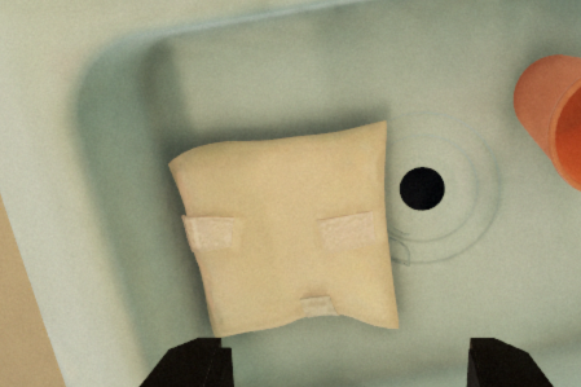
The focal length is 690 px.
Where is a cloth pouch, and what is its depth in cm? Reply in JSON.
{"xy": [298, 249], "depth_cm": 24.9}
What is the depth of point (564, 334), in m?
0.290
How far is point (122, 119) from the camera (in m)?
0.222
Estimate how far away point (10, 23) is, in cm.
17.9
